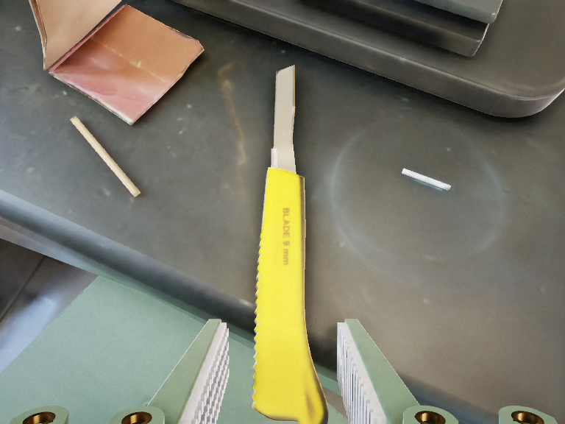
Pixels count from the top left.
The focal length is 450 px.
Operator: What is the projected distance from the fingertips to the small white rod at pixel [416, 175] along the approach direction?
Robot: 0.056 meters
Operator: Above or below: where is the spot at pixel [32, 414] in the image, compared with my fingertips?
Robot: below
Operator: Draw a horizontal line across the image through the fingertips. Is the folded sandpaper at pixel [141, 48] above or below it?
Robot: above
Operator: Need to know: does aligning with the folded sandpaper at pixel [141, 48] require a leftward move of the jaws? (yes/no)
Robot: yes
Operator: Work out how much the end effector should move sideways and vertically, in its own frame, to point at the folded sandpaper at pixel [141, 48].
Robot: left 0.079 meters, up 0.136 meters
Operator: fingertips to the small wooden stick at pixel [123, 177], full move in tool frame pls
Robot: left 0.078 meters, up 0.065 meters, forward 0.054 meters
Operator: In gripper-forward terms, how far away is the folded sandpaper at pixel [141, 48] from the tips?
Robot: 0.093 meters
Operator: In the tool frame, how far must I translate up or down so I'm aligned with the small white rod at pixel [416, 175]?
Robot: up 0.065 meters
